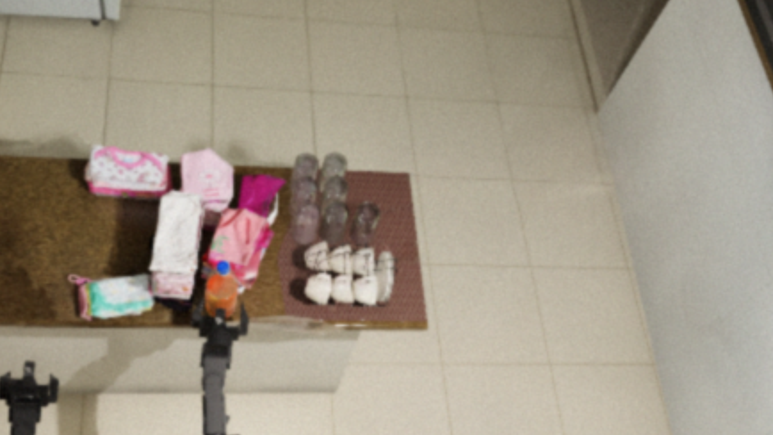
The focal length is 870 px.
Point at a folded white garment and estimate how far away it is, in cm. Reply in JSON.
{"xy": [182, 245], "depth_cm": 223.9}
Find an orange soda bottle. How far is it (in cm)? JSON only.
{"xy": [225, 293], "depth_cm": 222.4}
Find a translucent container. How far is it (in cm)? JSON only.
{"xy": [303, 232], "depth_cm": 246.9}
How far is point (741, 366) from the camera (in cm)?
304.0
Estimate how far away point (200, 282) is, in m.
2.406
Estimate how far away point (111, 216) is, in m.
2.460
